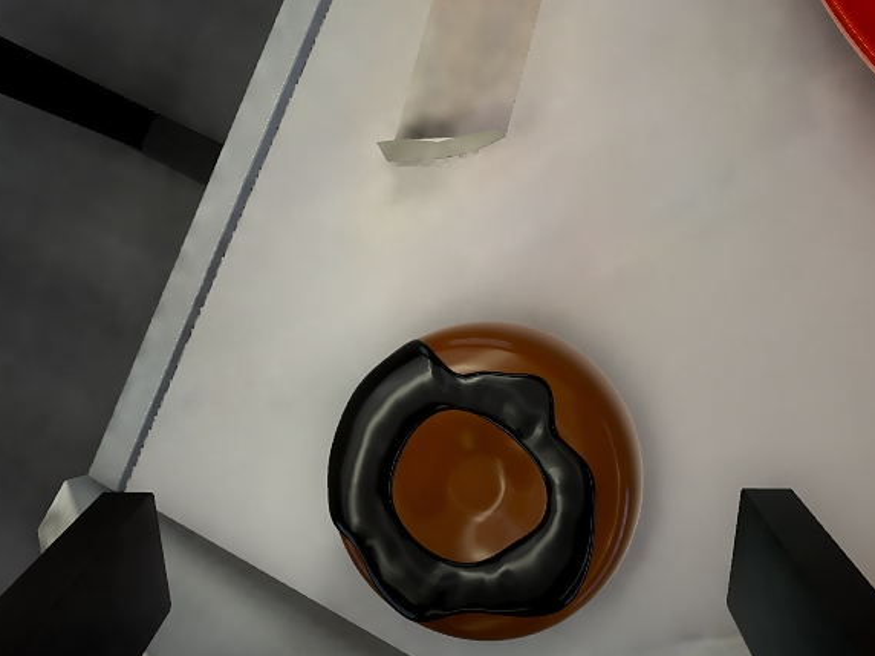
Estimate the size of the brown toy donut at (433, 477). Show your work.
Physical span ≈ 5.6 cm
Edges: (374, 367), (599, 592)
Span in the image = √((599 - 374)² + (592 - 367)²) = 318 px
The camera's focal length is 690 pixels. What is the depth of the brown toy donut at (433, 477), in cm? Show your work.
Depth = focal length · physical span / span in the image = 690 · 5.6 / 318 = 12.2 cm
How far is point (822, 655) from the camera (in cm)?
7.8
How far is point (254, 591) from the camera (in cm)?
15.8
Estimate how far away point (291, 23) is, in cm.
15.4
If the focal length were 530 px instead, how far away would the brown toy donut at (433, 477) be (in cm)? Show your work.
Depth = focal length · physical span / span in the image = 530 · 5.6 / 318 = 9.3 cm
